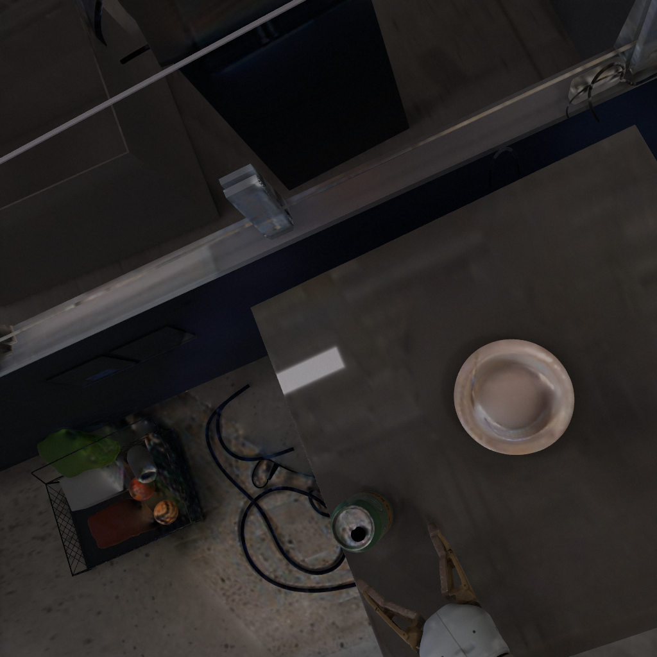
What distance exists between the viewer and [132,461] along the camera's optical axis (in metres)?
1.87

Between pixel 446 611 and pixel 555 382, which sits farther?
pixel 555 382

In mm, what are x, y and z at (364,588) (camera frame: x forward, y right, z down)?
(754, 43, 315)

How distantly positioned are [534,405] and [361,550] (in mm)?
303

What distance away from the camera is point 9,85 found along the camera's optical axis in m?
2.00

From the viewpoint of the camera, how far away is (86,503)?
1896 mm

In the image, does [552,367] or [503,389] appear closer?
[552,367]

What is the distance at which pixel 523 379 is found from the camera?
855 mm

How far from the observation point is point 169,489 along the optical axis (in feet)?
6.28

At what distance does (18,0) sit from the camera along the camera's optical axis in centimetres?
171.0

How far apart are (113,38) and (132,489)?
1.32 metres

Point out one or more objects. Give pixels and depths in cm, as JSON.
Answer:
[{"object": "striped ball", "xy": [162, 514], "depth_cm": 183.3}, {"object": "reddish-brown slab", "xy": [125, 514], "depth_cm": 187.6}, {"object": "black wire basket", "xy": [84, 532], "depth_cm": 196.9}, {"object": "green soda can", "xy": [371, 523], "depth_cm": 76.8}, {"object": "bowl", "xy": [503, 401], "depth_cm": 85.8}, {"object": "grey can", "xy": [142, 467], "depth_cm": 183.5}]

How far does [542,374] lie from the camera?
0.83 m

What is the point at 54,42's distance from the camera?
1.89 m

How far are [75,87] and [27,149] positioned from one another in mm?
1677

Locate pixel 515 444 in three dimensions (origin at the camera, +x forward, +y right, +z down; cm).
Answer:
(80.5, 24.2, 15.1)

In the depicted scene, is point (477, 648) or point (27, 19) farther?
point (27, 19)

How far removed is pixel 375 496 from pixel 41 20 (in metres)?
1.72
